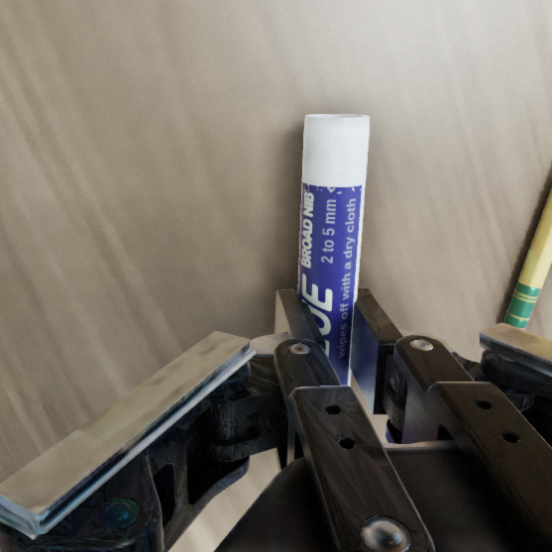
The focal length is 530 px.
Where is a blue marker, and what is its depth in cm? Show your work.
Position in the image: (322, 172)
Opposite edges: (299, 246), (360, 250)
Apparent span = sqrt((360 - 299)^2 + (250 - 246)^2) = 61 px
True span: about 1.7 cm
Depth = focal length * true span / apparent span = 530 * 1.7 / 61 = 14.8 cm
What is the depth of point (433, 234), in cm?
17.0
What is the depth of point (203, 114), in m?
0.15
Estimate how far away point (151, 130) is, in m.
0.16
